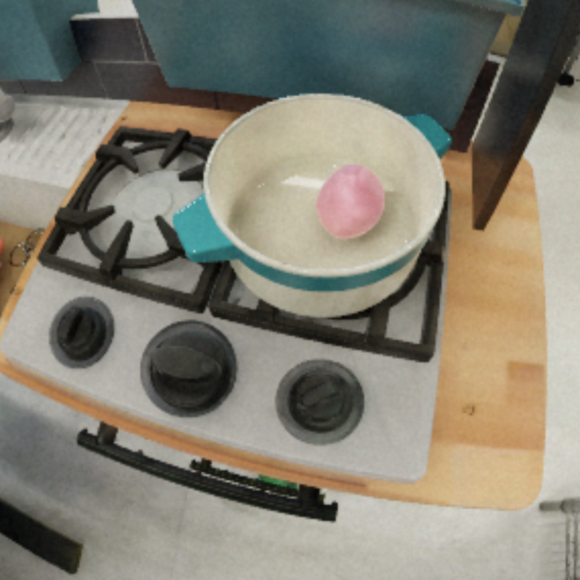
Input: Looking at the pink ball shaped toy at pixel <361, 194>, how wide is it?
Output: 4.2 centimeters
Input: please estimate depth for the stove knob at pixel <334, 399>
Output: 21.5 centimeters
